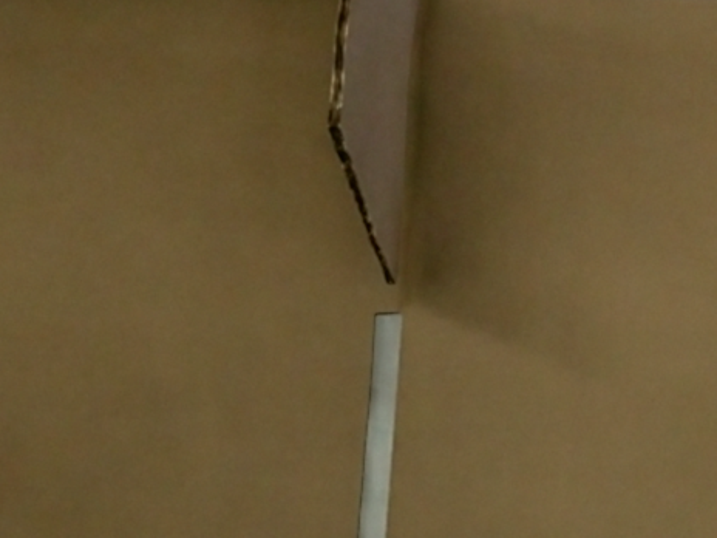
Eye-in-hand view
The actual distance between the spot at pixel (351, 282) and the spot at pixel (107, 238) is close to 0.043 m.
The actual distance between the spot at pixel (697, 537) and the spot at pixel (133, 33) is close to 0.131 m.
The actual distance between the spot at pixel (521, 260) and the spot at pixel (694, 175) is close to 0.033 m.
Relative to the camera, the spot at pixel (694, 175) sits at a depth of 0.194 m.
